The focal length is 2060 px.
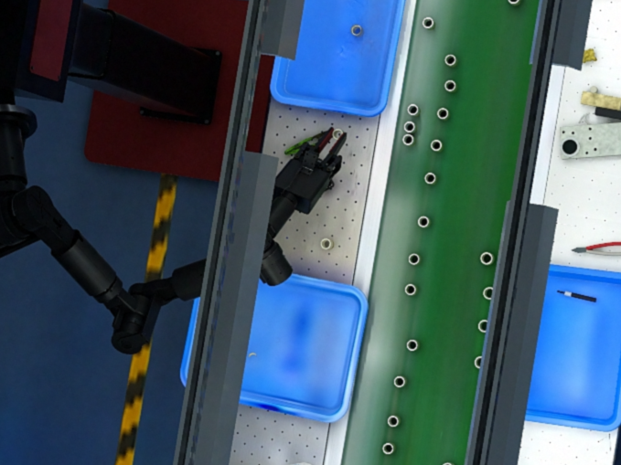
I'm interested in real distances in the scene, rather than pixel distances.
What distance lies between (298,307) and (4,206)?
2.432ft

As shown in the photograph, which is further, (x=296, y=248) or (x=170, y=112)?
(x=170, y=112)

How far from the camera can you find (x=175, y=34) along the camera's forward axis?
17.444 feet

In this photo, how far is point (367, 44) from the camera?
447.8cm

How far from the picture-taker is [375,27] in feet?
14.685

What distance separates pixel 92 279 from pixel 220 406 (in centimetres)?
54.7

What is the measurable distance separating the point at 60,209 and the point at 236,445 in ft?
3.802

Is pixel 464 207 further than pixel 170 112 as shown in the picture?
No

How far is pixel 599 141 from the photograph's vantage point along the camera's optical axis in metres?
4.332

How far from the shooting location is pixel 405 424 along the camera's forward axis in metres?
4.420

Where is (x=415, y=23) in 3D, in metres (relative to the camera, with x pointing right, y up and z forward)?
(0.227, 0.453, 4.464)

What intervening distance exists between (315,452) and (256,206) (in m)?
0.892

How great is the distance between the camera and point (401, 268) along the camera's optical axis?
4.440 meters

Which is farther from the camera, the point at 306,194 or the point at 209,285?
the point at 306,194

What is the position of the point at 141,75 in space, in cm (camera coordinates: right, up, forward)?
(-39.2, 36.5, 477.9)

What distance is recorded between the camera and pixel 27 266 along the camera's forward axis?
5420mm

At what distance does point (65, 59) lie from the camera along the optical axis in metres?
4.318
